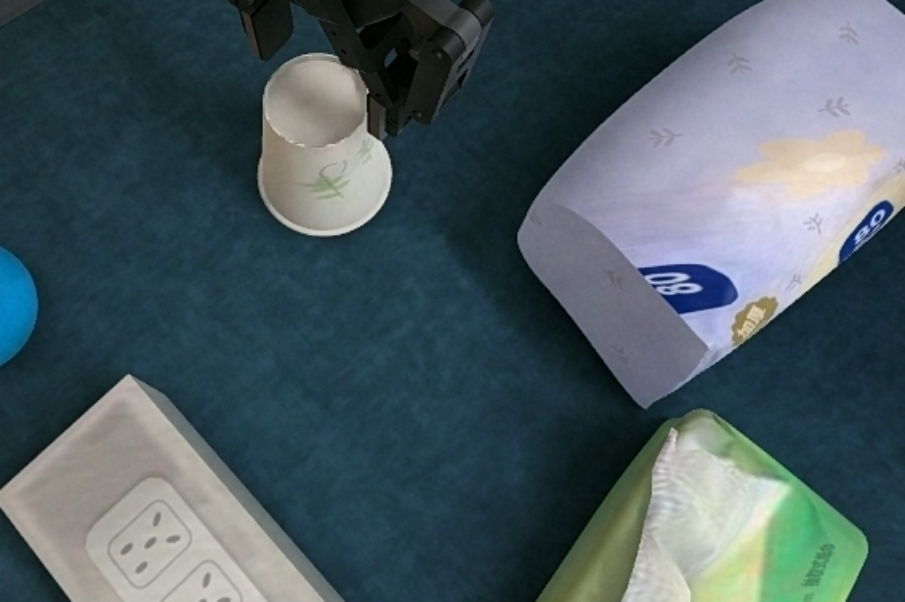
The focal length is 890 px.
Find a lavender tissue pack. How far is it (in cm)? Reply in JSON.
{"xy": [742, 183], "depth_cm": 37.4}
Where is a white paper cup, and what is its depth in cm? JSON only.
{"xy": [317, 111], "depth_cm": 42.0}
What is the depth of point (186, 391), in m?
0.455
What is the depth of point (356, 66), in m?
0.328
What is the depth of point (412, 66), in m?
0.345
